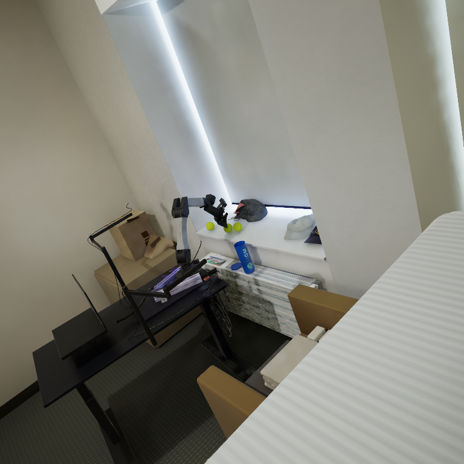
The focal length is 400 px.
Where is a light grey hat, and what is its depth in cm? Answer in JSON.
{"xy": [296, 230], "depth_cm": 240.3}
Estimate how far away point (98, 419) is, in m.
2.26
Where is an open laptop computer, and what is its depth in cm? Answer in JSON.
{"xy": [77, 340], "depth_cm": 205.8}
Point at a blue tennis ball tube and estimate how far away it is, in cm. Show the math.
Position in the image: (240, 246)
Opposite edges: (238, 241), (251, 273)
Apparent span = sqrt((251 - 238)^2 + (273 - 241)^2) = 35 px
Real span: about 21.6 cm
Distance = focal length * real span / apparent span = 400 * 21.6 / 35 = 246.9 cm
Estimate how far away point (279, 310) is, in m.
2.47
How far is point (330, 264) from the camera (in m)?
2.08
